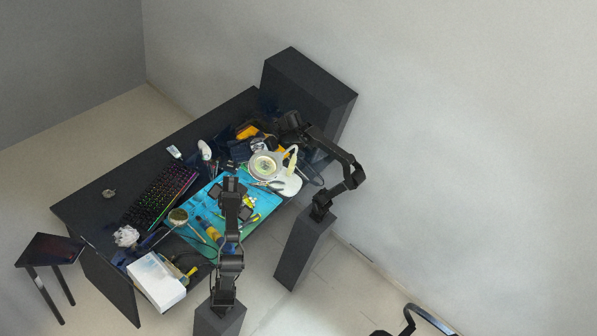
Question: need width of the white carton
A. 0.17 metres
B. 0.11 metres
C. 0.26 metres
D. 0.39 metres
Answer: B

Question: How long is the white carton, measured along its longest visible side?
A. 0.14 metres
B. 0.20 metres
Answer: B

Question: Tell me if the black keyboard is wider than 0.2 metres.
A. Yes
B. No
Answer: B

